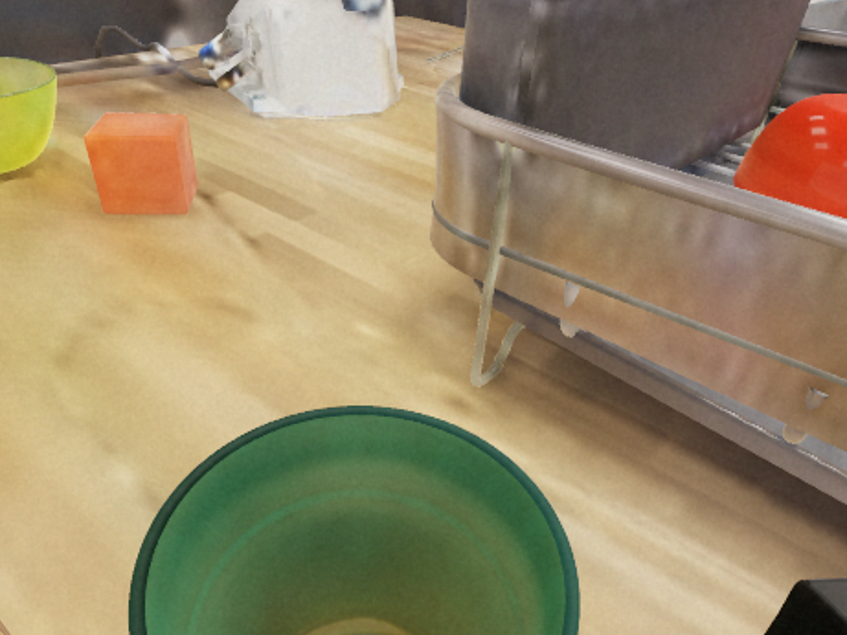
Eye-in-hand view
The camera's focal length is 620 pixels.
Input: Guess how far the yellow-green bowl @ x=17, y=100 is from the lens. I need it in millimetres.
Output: Depth: 407 millimetres.
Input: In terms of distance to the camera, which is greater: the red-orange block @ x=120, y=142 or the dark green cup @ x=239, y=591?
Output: It's the red-orange block.
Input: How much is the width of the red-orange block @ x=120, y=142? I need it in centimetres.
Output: Just about 6.5 centimetres.
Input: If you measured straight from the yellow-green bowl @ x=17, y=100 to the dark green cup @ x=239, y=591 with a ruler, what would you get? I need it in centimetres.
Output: It's about 41.4 centimetres.
